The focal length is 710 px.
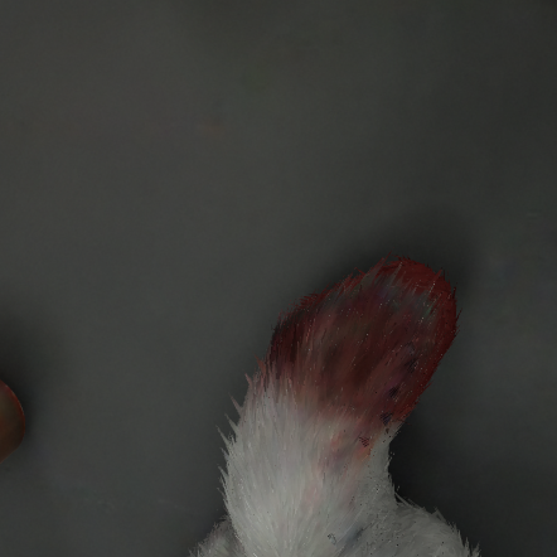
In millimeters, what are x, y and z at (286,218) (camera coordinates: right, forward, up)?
(3, 256, 22)

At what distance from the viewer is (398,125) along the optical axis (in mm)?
239

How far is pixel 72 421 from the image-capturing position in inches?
11.90

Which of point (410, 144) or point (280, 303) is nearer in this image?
point (410, 144)

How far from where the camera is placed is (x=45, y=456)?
0.311 m

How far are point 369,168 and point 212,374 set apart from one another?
10.3cm

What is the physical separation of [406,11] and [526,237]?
0.085 m

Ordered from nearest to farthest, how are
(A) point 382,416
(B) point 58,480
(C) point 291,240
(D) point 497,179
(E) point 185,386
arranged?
(A) point 382,416
(D) point 497,179
(C) point 291,240
(E) point 185,386
(B) point 58,480

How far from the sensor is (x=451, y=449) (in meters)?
0.267

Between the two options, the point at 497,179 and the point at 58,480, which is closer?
the point at 497,179

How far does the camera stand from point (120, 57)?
9.98 inches

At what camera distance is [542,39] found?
0.727 ft

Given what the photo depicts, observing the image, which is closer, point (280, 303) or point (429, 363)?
point (429, 363)

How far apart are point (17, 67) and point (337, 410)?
0.170m

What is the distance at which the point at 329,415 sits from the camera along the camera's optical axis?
0.216 metres

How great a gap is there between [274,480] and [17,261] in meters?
0.139

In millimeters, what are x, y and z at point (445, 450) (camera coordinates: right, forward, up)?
(64, 268, -66)

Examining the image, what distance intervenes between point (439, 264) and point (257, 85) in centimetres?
8.9

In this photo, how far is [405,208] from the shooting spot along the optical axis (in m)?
0.246

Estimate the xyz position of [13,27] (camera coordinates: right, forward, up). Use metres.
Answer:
(-0.095, 0.259, 0.090)

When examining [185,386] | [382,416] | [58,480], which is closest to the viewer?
[382,416]

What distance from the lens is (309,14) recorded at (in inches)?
9.26
